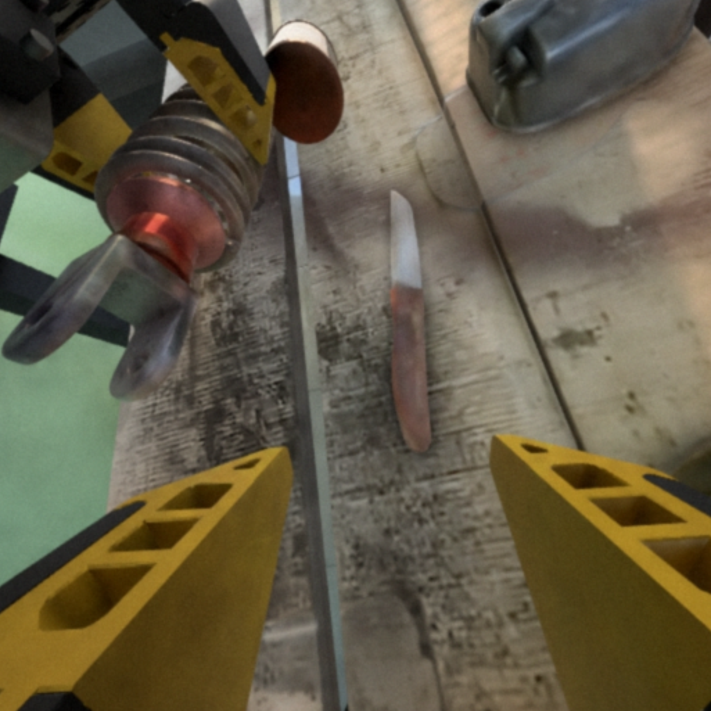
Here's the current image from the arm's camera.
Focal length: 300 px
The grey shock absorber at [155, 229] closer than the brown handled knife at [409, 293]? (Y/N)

Y

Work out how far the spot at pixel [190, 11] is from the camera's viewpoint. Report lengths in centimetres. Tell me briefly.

Roughly 10.3cm from the viewpoint.

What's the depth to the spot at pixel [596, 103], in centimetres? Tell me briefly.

15.3cm, roughly.

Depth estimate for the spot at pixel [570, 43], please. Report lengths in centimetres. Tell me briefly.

Maybe 13.1cm.

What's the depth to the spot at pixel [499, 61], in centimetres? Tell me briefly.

Close to 15.9cm.

